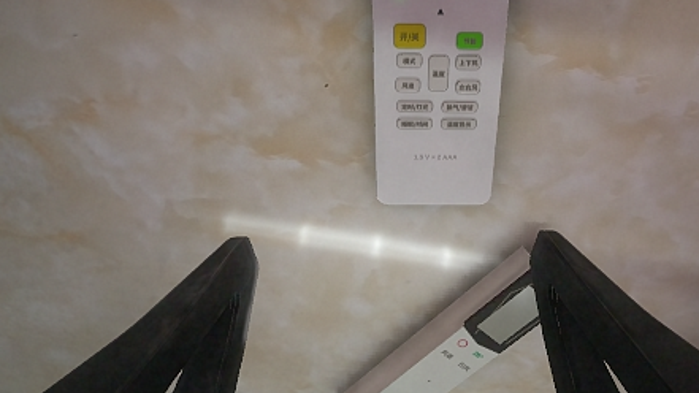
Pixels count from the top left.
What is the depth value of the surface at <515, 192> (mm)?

177 mm

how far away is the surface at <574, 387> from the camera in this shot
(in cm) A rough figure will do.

8 cm

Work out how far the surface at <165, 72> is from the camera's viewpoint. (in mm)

176 mm

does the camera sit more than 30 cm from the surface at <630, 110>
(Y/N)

N

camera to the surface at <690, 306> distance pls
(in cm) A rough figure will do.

19 cm

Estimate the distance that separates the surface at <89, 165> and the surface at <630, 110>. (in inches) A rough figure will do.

10 in

